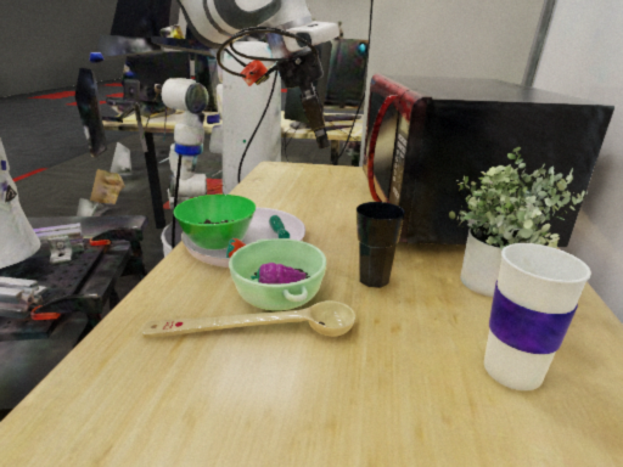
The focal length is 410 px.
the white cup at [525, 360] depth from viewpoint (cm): 47
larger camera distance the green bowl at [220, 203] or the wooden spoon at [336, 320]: green bowl
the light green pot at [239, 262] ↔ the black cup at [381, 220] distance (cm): 25
